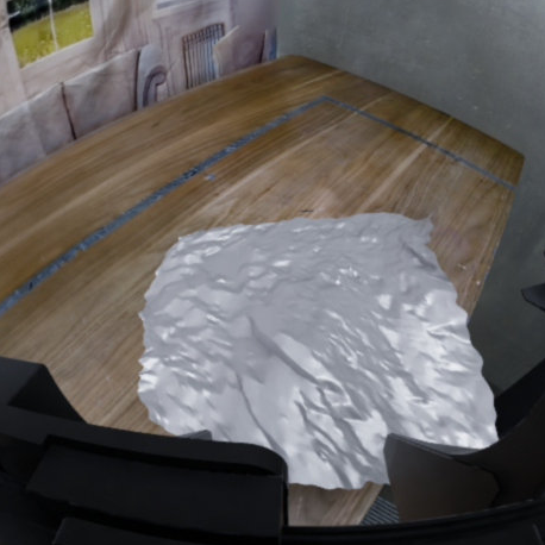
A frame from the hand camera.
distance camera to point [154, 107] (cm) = 74.4
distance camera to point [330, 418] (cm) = 25.0
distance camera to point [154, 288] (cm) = 33.6
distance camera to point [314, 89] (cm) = 86.3
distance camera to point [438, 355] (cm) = 27.7
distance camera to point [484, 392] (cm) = 24.6
